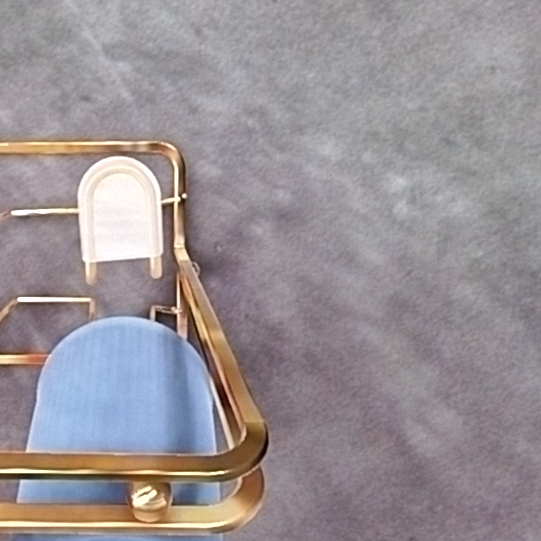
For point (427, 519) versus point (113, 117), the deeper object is point (427, 519).
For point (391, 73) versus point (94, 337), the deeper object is point (391, 73).
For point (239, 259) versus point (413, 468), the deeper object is point (413, 468).
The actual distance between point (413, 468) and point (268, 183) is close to 20.7 centimeters.
